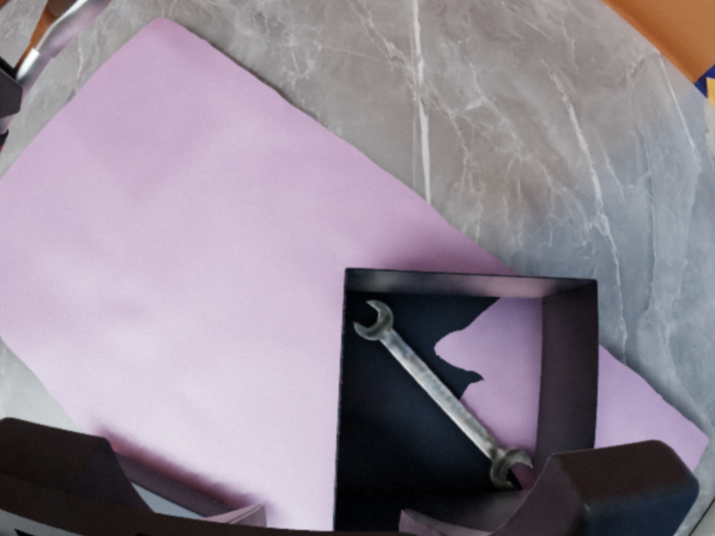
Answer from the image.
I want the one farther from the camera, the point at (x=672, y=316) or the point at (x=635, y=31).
The point at (x=635, y=31).
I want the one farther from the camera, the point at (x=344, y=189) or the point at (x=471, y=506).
The point at (x=344, y=189).
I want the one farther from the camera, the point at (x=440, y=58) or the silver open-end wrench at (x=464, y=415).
The point at (x=440, y=58).
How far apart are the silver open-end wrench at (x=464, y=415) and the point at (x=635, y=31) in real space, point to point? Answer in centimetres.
36.8 centimetres.
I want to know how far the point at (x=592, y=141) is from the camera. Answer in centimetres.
30.2 centimetres.
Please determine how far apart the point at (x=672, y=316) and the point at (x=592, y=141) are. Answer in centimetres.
14.4 centimetres.
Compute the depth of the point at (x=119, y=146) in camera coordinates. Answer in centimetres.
28.7 centimetres.
